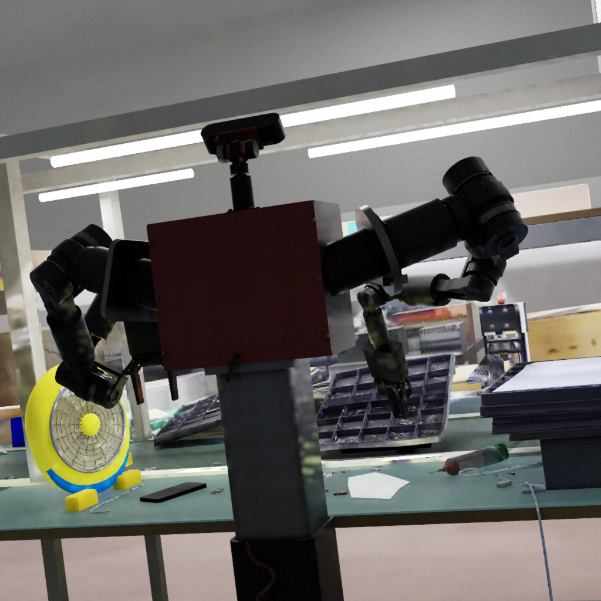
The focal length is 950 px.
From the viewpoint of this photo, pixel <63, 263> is 1.90 m away.
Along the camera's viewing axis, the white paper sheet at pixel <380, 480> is 2.11 m out.
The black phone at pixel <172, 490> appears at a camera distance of 2.25 m.
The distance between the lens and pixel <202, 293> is 1.67 m.
